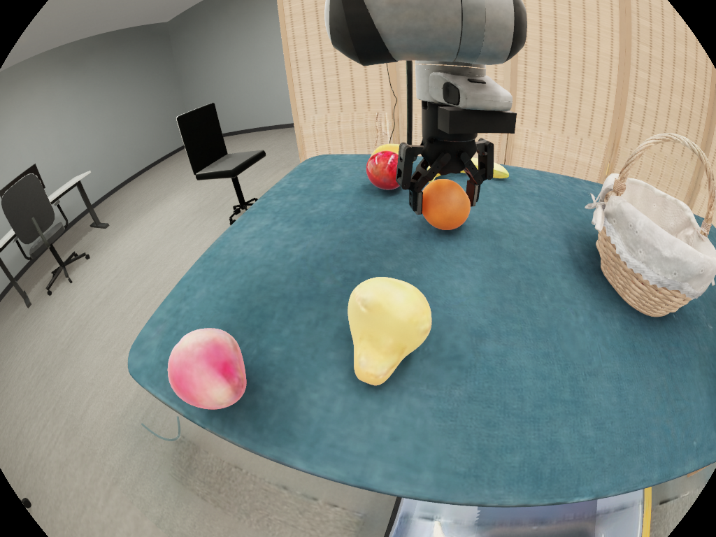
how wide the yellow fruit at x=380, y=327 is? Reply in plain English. roughly 6.8 centimeters
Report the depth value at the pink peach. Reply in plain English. It's roughly 19.5 centimeters from the lens.
